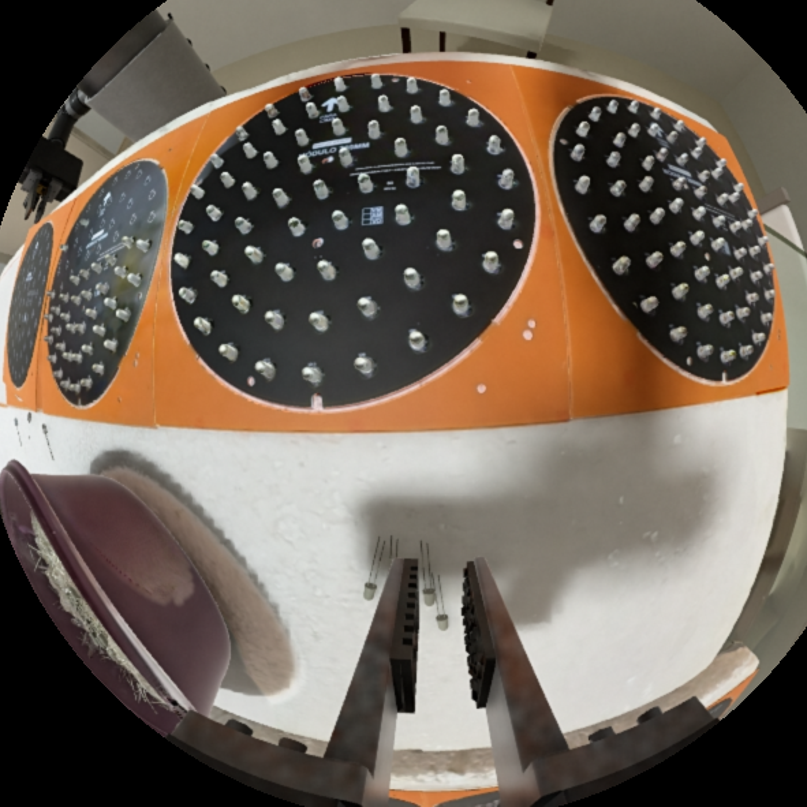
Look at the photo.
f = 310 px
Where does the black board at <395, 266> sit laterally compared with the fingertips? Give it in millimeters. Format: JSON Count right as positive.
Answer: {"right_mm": -16}
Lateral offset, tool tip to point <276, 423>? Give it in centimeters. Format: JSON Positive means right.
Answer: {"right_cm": -6.6}
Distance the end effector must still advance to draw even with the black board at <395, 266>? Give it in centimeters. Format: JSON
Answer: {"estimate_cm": 3.8}
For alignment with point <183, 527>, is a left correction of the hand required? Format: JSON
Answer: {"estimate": true}
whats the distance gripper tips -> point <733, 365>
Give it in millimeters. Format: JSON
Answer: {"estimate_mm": 181}
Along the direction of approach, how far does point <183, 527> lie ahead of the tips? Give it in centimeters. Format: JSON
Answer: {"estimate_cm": 4.0}
